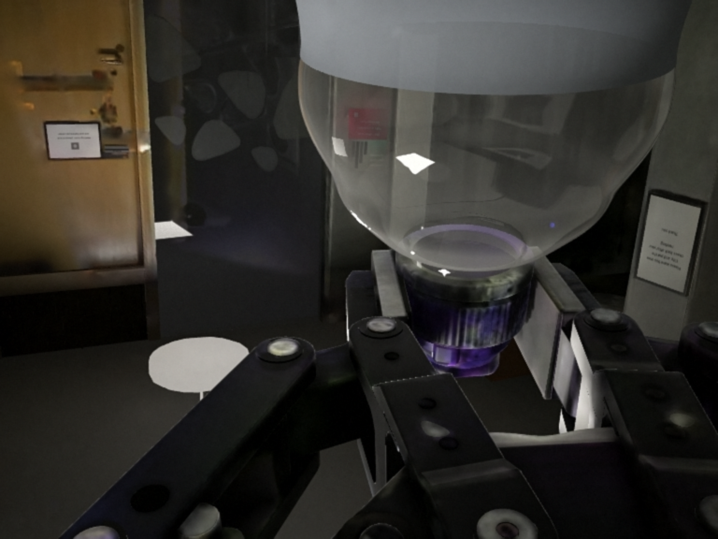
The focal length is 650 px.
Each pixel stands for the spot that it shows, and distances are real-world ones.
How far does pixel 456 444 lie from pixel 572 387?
0.051m

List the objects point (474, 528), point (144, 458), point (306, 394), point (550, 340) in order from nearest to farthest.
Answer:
point (474, 528)
point (144, 458)
point (306, 394)
point (550, 340)

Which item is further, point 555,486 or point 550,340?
point 550,340

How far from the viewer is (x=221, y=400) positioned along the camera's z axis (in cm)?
10.3

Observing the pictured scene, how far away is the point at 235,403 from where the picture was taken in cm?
10.2

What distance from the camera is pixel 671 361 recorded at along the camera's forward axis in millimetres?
121

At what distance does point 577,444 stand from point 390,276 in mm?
64

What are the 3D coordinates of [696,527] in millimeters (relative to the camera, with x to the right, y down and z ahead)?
(37, 28, 71)

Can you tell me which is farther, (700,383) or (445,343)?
(445,343)

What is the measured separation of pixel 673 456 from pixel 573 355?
0.043 meters

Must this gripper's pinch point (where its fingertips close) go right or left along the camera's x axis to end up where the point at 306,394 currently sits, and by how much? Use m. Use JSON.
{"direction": "left", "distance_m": 0.034}

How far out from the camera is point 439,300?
0.142m

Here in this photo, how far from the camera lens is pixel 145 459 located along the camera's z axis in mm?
91

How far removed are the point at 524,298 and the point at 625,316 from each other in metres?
0.026

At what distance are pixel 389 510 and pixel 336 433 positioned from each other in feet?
0.134

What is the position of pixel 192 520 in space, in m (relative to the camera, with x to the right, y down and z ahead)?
(-0.021, 0.032, 0.083)

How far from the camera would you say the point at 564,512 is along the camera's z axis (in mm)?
82

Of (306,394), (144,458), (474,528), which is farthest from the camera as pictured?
(306,394)

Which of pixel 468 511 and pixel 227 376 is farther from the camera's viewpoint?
pixel 227 376

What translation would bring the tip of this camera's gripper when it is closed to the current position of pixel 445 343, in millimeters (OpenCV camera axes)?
(-5, 13, -24)

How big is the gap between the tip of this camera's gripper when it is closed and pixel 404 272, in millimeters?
28

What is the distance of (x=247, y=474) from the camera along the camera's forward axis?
0.355 ft

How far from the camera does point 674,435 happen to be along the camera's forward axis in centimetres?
8.8

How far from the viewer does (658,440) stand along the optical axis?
0.087m

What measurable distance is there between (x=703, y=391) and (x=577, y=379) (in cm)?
2.2

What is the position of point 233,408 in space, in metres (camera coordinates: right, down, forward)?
(-0.020, 0.022, 0.101)
